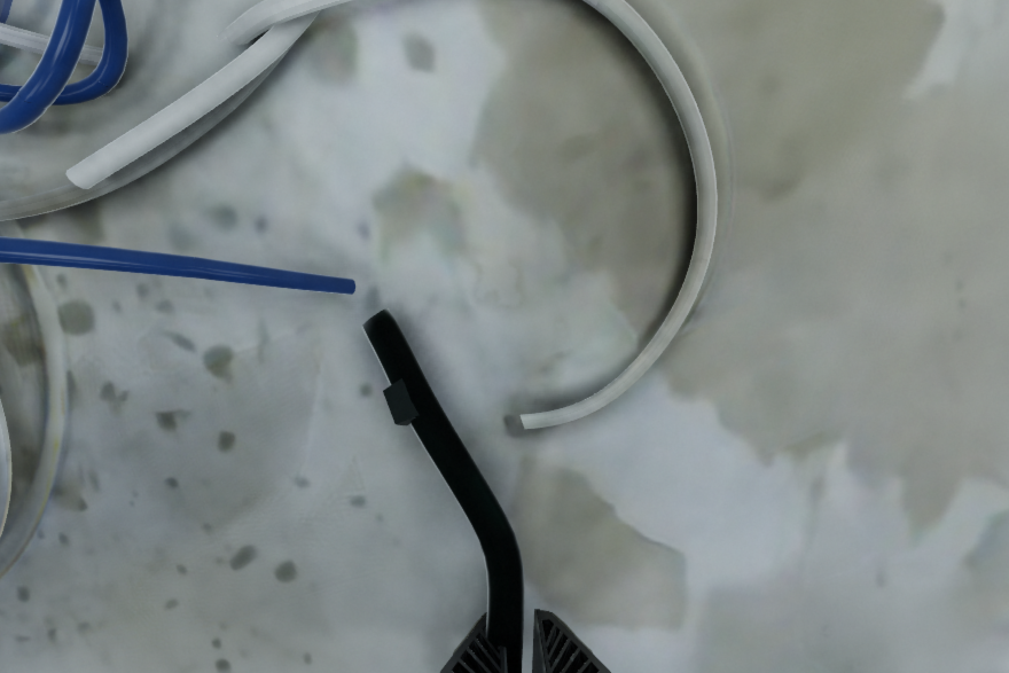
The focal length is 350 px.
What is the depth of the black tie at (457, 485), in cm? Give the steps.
Physical size ≈ 10.8 cm
Edges: (389, 309), (522, 654)
Size in the image = sqrt((522 - 389)^2 + (654 - 309)^2) = 370 px
Distance = focal length * physical size / size in the image = 350 * 10.8 / 370 = 10.2 cm
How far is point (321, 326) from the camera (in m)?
0.117
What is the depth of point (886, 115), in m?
0.109
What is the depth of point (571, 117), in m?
0.109
